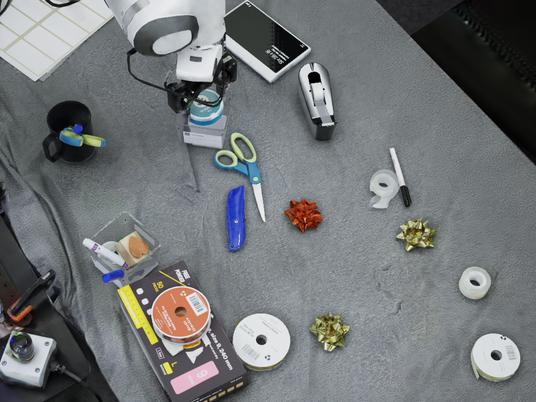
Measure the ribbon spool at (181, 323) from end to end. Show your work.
Actual size ~ 10.1 cm
Opposite edges: (181, 286), (181, 345)
Size in the image = 345 - 286 = 59 px
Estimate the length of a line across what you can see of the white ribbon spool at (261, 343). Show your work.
Actual size ~ 10.1 cm
Opposite edges: (261, 313), (261, 371)
Size in the image = 371 - 313 = 58 px
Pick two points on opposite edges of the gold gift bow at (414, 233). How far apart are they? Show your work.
Actual size ~ 7.3 cm
Opposite edges: (396, 236), (435, 230)
Size in the image = sqrt((435 - 396)**2 + (236 - 230)**2) = 39 px
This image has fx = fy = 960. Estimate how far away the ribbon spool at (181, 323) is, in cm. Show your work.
Distance from the camera = focal length * actual size / size in the image = 960 * 10.1 / 59 = 164.3 cm
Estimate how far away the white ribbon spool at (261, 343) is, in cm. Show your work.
Distance from the camera = focal length * actual size / size in the image = 960 * 10.1 / 58 = 167.2 cm
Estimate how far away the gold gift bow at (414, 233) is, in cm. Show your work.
Distance from the camera = focal length * actual size / size in the image = 960 * 7.3 / 39 = 179.7 cm
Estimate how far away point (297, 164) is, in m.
1.882
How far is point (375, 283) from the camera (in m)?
1.754
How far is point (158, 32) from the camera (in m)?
1.550
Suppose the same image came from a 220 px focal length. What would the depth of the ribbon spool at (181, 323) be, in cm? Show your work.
Distance from the camera = focal length * actual size / size in the image = 220 * 10.1 / 59 = 37.7 cm
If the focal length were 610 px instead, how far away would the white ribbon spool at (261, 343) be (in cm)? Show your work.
Distance from the camera = focal length * actual size / size in the image = 610 * 10.1 / 58 = 106.2 cm
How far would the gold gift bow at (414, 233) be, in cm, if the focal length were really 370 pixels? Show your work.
Distance from the camera = focal length * actual size / size in the image = 370 * 7.3 / 39 = 69.3 cm
